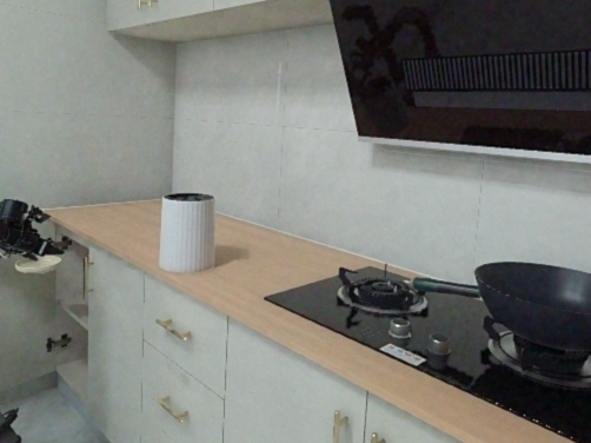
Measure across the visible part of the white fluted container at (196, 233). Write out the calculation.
Real span ≈ 14.5 cm
Edge pixels: (161, 231), (215, 234)
Span in pixels = √((215 - 161)² + (234 - 231)²) = 54 px
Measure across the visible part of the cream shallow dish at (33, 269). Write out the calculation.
Real span ≈ 15.2 cm
Edge pixels: (15, 265), (59, 265)
Span in pixels = 59 - 15 = 44 px
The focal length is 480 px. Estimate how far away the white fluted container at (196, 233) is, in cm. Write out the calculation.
Distance = focal length · real span / span in pixels = 480 · 14.5 / 54 = 128.9 cm
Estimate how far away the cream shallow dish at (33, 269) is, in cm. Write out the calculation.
Distance = focal length · real span / span in pixels = 480 · 15.2 / 44 = 165.8 cm
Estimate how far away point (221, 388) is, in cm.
115.5
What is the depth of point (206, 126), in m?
2.176
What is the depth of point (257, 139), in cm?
193.0
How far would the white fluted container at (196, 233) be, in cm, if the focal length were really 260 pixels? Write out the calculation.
Distance = focal length · real span / span in pixels = 260 · 14.5 / 54 = 69.8 cm
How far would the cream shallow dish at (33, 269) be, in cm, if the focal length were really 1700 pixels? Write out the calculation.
Distance = focal length · real span / span in pixels = 1700 · 15.2 / 44 = 587.3 cm
